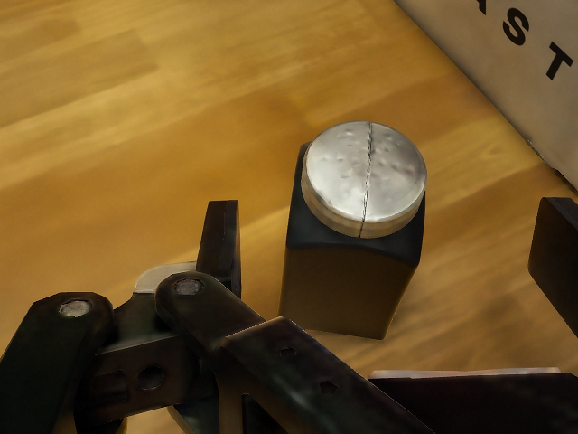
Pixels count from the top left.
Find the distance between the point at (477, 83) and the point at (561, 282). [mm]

134

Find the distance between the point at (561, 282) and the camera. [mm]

148

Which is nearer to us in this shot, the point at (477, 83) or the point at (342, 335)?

point at (342, 335)

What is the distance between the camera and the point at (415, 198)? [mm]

156

